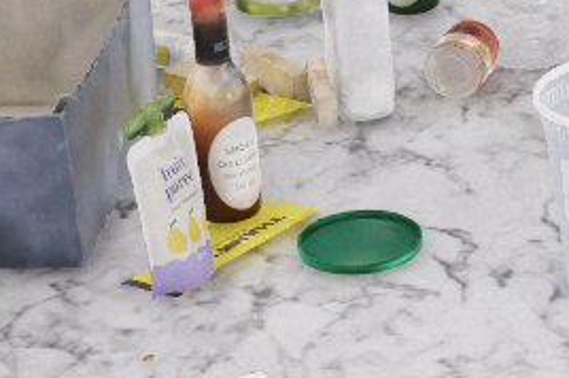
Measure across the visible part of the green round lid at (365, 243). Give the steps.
True size: about 9.0 cm
Endpoints: (297, 243), (422, 243)
Apparent size = 422 - 297 = 125 px
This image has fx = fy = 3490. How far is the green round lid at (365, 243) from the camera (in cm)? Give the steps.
Distance from the camera = focal length * true size / apparent size = 3490 * 9.0 / 125 = 251.3 cm
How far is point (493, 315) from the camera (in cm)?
230.0
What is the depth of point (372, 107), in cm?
259.8
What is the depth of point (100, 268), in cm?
242.6
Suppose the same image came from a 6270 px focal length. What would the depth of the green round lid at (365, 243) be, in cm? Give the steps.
Distance from the camera = focal length * true size / apparent size = 6270 * 9.0 / 125 = 451.4 cm
